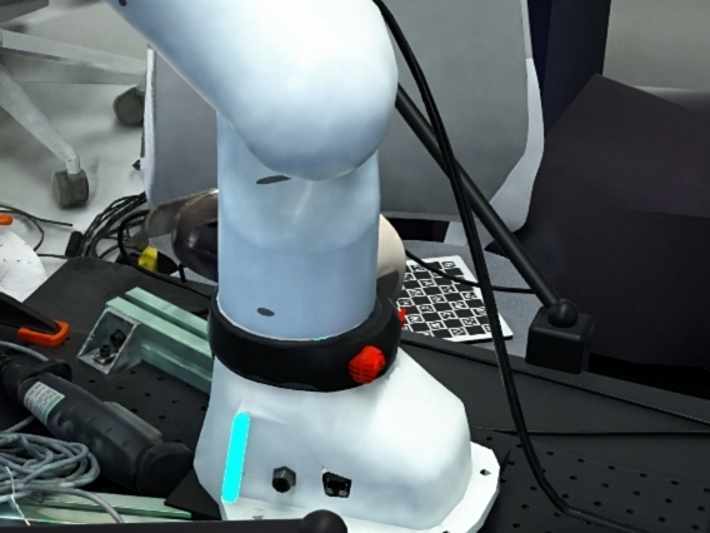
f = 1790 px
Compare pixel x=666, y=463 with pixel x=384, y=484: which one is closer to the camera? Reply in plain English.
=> Between pixel x=666, y=463 and pixel x=384, y=484, the lens is nearest to pixel x=384, y=484.
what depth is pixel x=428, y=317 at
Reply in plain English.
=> Pixel x=428, y=317 sits 2.06 meters from the camera.
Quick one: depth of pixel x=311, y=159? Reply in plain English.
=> From the viewpoint of this photo, pixel x=311, y=159 is 1.06 meters away.
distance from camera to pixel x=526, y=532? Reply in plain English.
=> Pixel x=526, y=532 lies at roughly 1.33 meters from the camera.
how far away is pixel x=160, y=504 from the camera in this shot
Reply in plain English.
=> Along the camera's viewing axis, pixel x=160, y=504 is 1.28 meters out.
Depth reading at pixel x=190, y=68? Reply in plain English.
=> The z-distance from the camera to pixel x=190, y=68 is 1.09 meters.
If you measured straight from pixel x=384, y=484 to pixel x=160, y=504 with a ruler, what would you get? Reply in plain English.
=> Taking depth into account, pixel x=384, y=484 and pixel x=160, y=504 are 0.17 meters apart.
